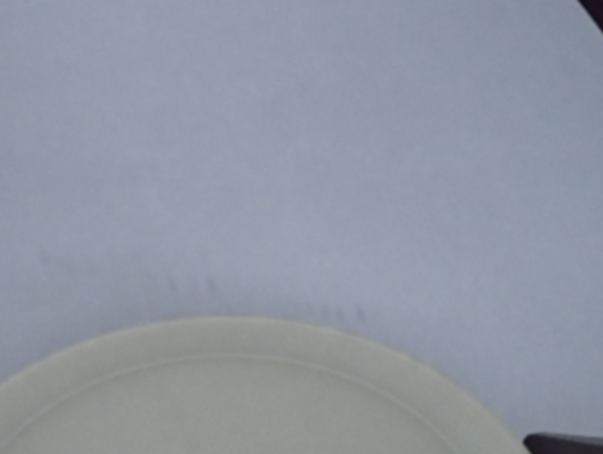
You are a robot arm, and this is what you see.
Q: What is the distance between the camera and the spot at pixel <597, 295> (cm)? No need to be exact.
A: 14 centimetres
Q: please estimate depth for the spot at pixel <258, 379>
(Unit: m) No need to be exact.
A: 0.08 metres
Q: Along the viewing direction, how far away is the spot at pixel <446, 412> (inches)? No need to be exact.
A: 3 inches
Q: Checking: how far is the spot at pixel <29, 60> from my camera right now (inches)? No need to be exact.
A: 6 inches
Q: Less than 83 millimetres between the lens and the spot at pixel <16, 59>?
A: No
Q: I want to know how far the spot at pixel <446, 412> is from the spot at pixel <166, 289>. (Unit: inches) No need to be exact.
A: 3 inches
